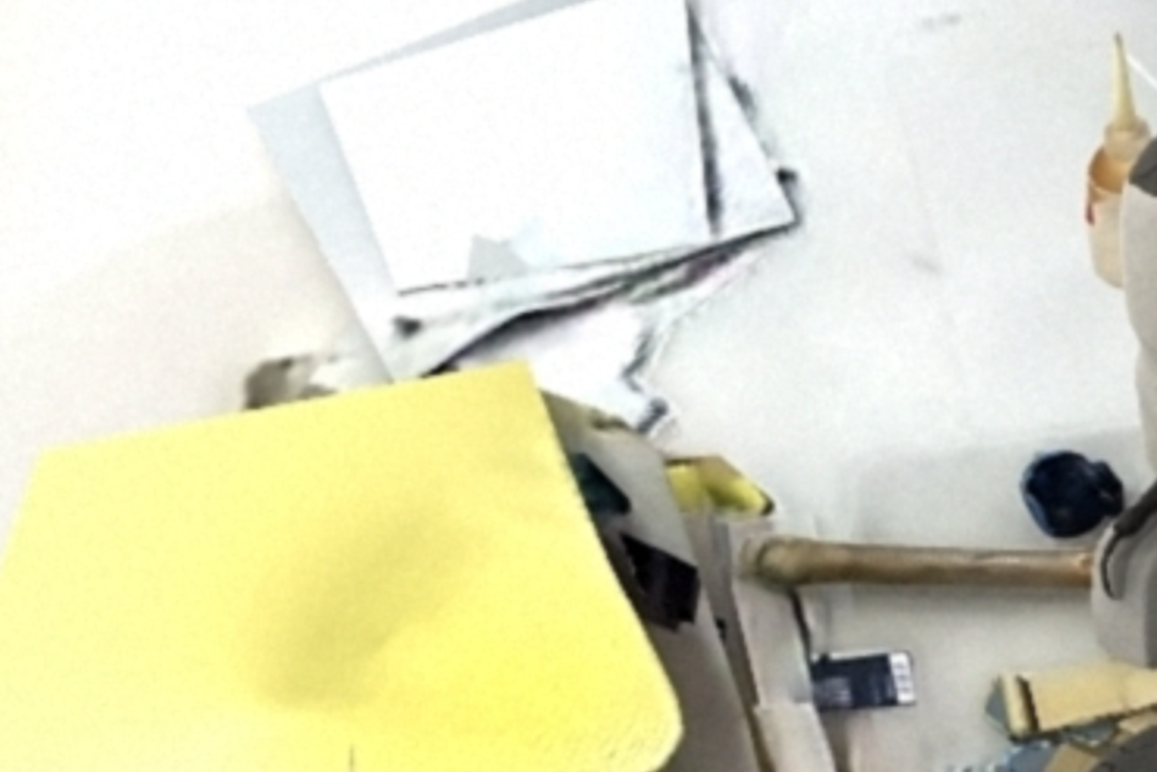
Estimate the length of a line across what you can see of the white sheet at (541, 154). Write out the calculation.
Physical size ≈ 25.8 cm
Edges: (366, 209), (696, 107)
Size in the image = √((696 − 366)² + (209 − 107)²) = 345 px
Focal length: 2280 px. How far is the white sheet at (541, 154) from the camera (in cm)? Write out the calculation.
Depth = focal length × physical size / size in the image = 2280 × 25.8 / 345 = 170.5 cm
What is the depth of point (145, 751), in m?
1.18
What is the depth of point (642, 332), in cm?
157.3
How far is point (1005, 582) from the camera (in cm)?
133.8
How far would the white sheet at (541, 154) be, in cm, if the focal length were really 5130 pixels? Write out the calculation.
Depth = focal length × physical size / size in the image = 5130 × 25.8 / 345 = 383.6 cm
